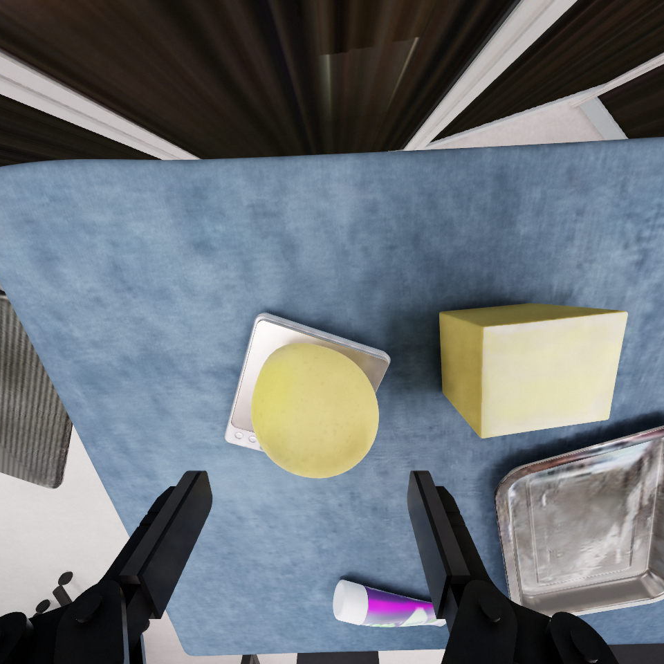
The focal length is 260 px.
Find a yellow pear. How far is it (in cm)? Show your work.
Location: (310, 430)
Endpoints: (299, 475), (330, 349)
Size in the image = sqrt((330 - 299)^2 + (475 - 349)^2) = 130 px
Physical size: about 6.9 cm
Distance from the camera = focal length * physical size / size in the image = 260 * 6.9 / 130 = 13.8 cm
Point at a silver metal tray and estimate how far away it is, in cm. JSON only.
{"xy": [582, 527], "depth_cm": 28.1}
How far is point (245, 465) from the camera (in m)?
0.250
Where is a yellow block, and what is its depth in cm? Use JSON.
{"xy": [501, 367], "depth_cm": 14.0}
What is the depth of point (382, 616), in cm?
29.4
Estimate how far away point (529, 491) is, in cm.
26.2
